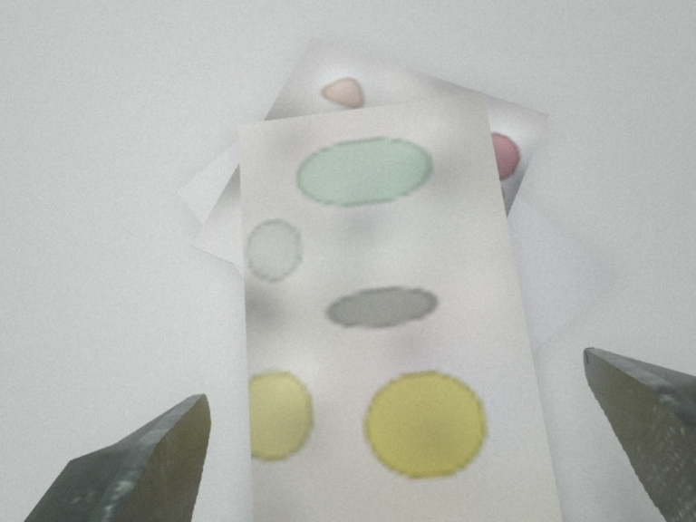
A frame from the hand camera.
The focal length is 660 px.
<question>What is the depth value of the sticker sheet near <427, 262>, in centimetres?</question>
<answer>17.5 cm</answer>
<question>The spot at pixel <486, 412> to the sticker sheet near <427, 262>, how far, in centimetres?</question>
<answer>4.1 cm</answer>
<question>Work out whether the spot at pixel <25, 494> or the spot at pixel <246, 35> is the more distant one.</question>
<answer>The spot at pixel <246, 35></answer>
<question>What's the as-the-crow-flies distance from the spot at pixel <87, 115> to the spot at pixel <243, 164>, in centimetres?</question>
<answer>6.0 cm</answer>
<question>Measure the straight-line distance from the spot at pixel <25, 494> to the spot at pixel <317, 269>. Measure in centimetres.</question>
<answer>9.3 cm</answer>
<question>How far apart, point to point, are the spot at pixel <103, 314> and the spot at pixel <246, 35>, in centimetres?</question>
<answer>10.2 cm</answer>
